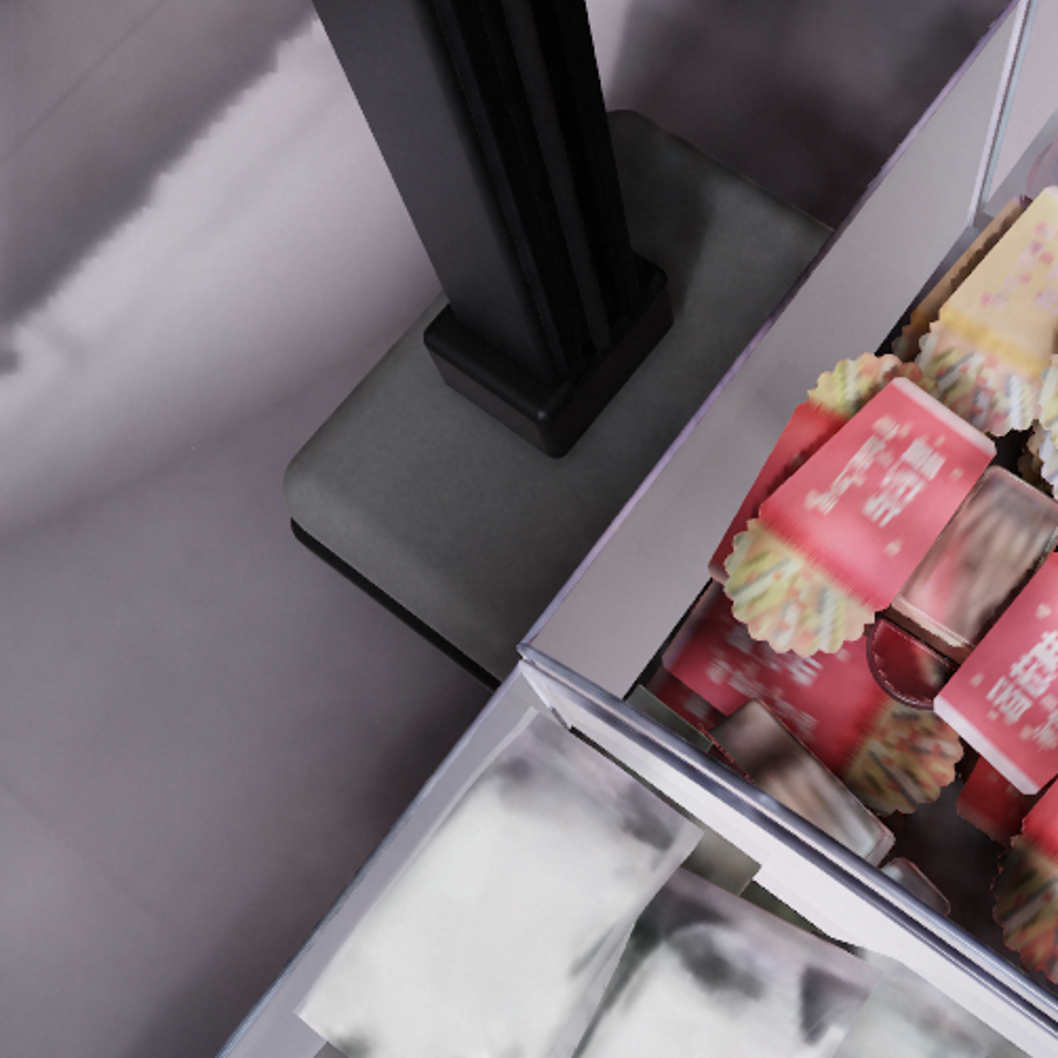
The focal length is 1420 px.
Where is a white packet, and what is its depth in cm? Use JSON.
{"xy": [452, 966], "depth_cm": 42.2}
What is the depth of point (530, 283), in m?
0.927
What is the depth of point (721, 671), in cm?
52.6
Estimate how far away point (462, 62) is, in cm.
70.7
